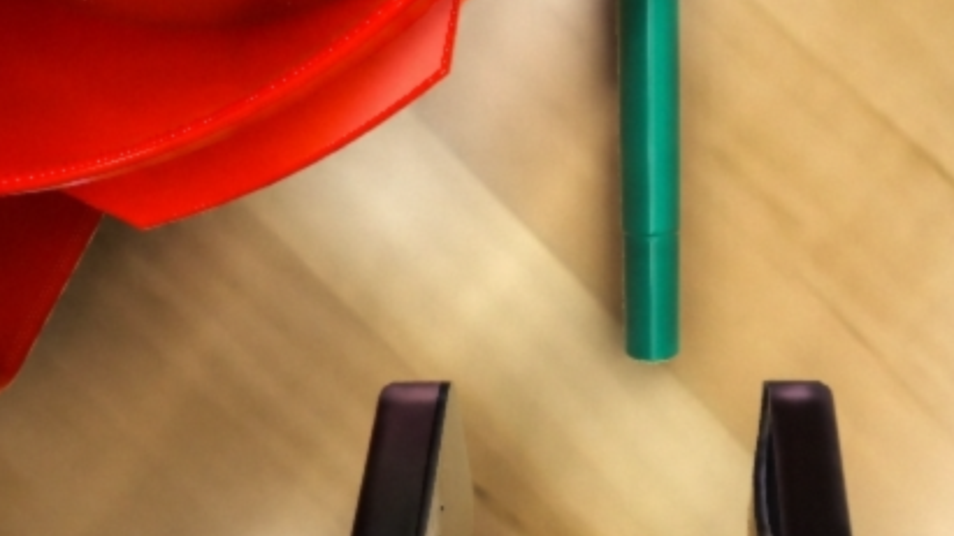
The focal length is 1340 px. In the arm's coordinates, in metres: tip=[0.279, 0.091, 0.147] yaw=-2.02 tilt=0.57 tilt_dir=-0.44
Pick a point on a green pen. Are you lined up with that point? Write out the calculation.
Green pen: pixel (658, 295)
Spot straight below the gripper: (623, 353)
Offset right in the picture ≈ 0.005 m
Offset up in the picture ≈ 0.010 m
Picture right, in the arm's axes = (cos(yaw), sin(yaw)) = (cos(-2.02), sin(-2.02)) = (-0.434, -0.901)
Picture up, in the arm's axes = (-sin(yaw), cos(yaw)) = (0.901, -0.434)
Move = offset right × picture right + offset up × picture up = 0.005 × (-0.434, -0.901) + 0.010 × (0.901, -0.434) = (0.007, -0.009) m
Target = tip + move = (0.279, 0.091) + (0.007, -0.009) = (0.286, 0.082) m
Length of the move = √(0.007² + (-0.009)²) = 0.011 m
Lined up (within 0.02 m)? 0.011 < 0.02, so yes
